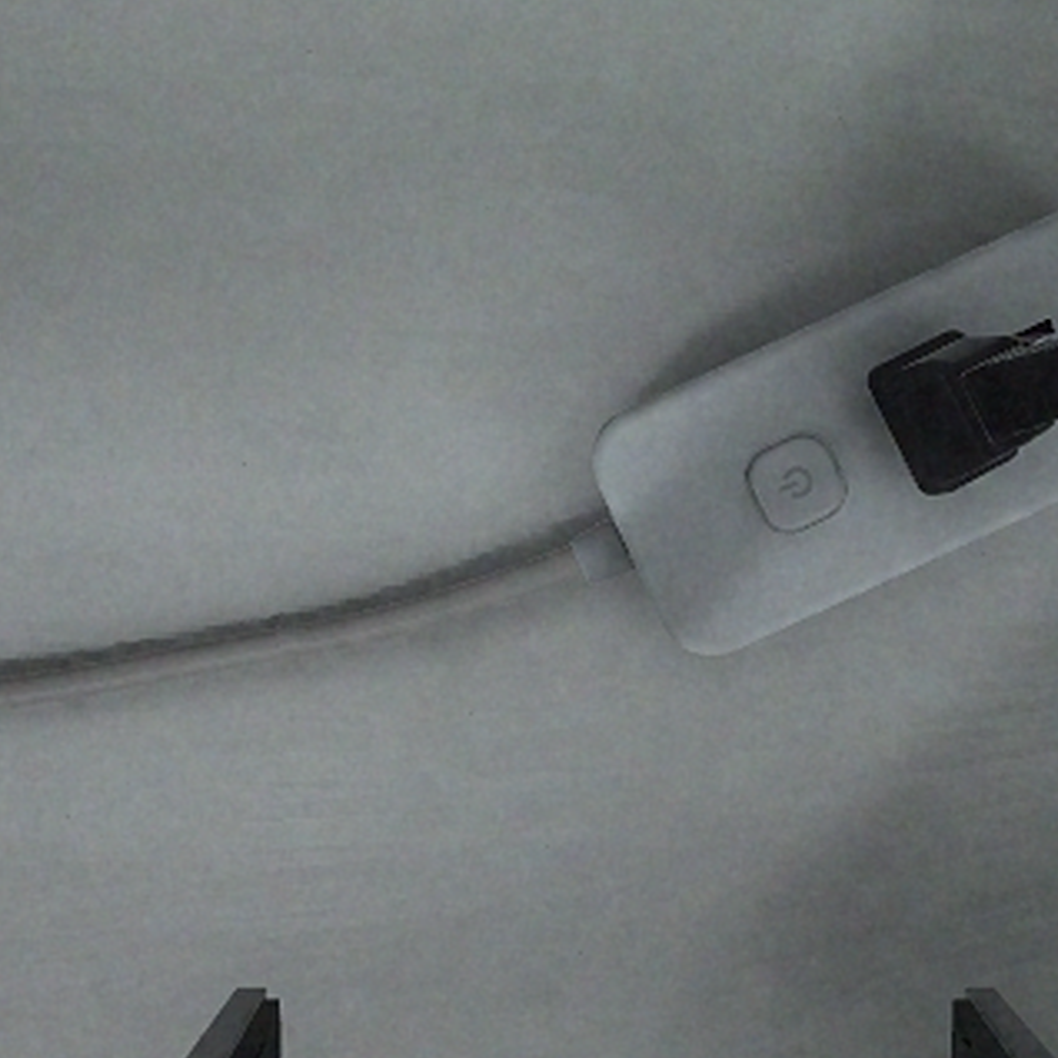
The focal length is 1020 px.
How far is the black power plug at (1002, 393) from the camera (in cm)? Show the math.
Physical span ≈ 2.0 cm
Edge pixels: (974, 336), (1027, 441)
Apparent span = √((1027 − 974)² + (441 − 336)²) = 118 px
Distance = focal length × physical span / apparent span = 1020 × 2.0 / 118 = 17.3 cm
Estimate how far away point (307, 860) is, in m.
0.219
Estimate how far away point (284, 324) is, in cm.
21.4
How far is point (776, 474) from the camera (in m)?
0.185
